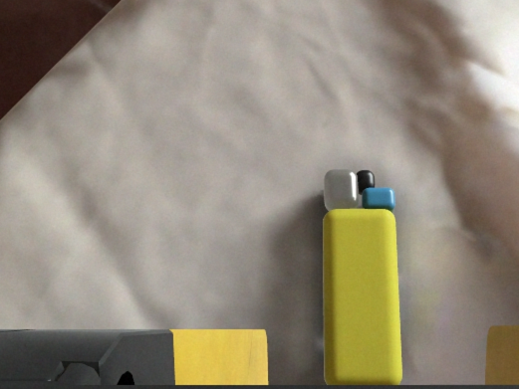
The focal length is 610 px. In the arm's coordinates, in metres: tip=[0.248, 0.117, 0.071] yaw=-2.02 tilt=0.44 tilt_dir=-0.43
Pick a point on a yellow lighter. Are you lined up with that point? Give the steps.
Yellow lighter: pixel (364, 270)
Where the gripper would land: (370, 368)
Error right in the picture ≈ -0.001 m
Error up in the picture ≈ 0.026 m
Picture right, in the arm's axes = (cos(yaw), sin(yaw)) = (cos(-2.02), sin(-2.02)) = (-0.434, -0.901)
Picture up, in the arm's axes = (-sin(yaw), cos(yaw)) = (0.901, -0.434)
Move = error right × picture right + error up × picture up = -0.001 × (-0.434, -0.901) + 0.026 × (0.901, -0.434) = (0.024, -0.010) m
New position = tip + move = (0.248, 0.117) + (0.024, -0.010) = (0.272, 0.107) m
Distance to move = √(0.024² + (-0.010)²) = 0.026 m
Lined up (within 0.02 m)? 0.026 ≥ 0.02, so no
